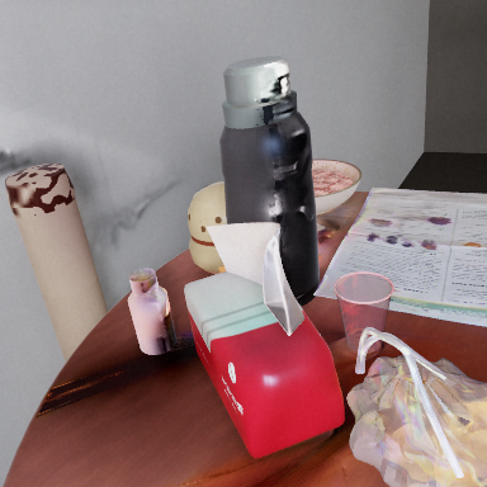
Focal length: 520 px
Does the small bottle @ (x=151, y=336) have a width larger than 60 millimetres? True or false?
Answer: false
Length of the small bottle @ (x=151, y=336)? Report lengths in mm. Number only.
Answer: 106
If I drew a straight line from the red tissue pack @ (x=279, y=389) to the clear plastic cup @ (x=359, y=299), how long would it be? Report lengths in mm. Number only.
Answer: 197
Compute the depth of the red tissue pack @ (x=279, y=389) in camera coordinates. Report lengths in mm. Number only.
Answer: 440
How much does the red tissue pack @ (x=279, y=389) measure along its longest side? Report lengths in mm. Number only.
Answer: 235
